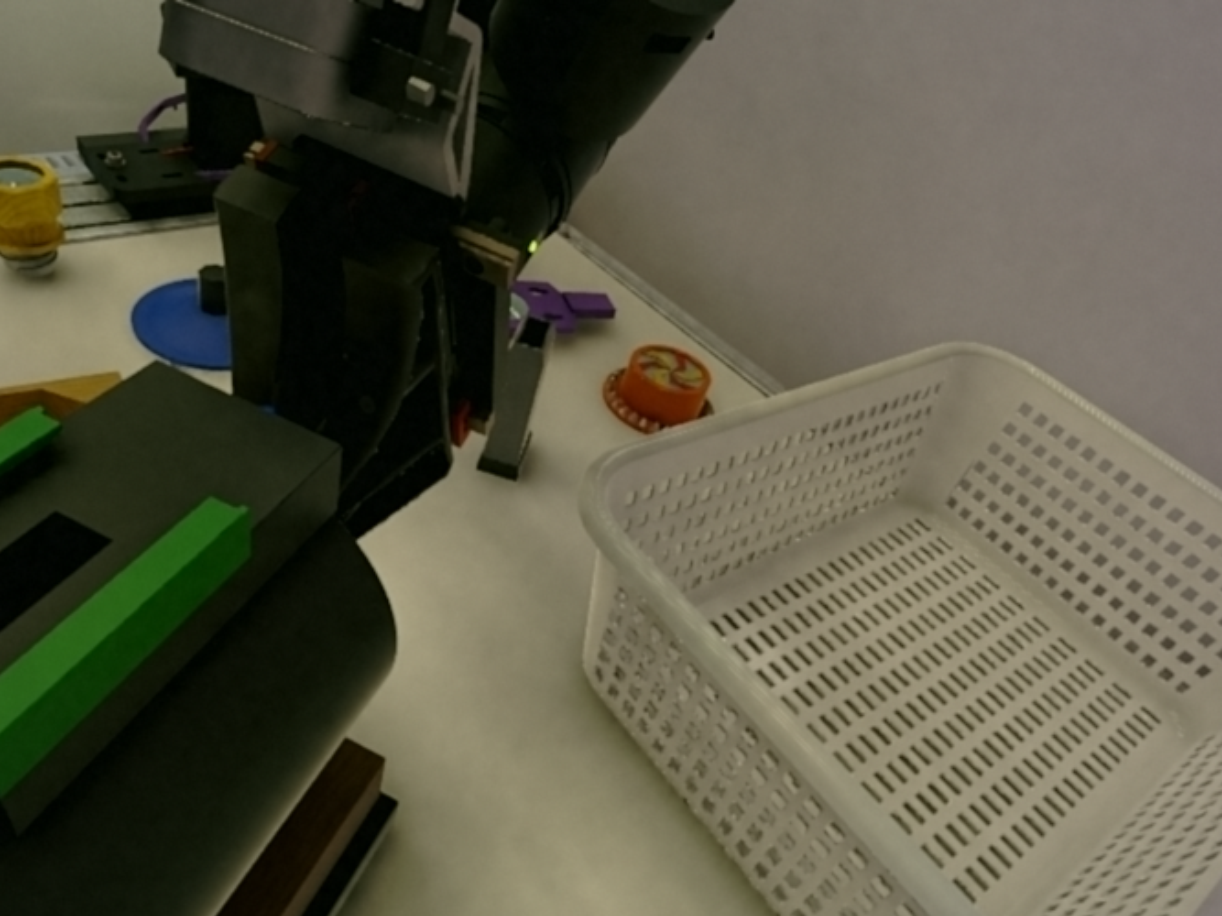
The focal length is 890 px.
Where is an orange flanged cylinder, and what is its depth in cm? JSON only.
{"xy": [656, 396], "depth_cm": 57.9}
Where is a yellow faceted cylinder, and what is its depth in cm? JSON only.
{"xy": [22, 211], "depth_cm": 52.5}
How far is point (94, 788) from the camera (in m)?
0.175
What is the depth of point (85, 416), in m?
0.209
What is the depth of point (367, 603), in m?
0.242
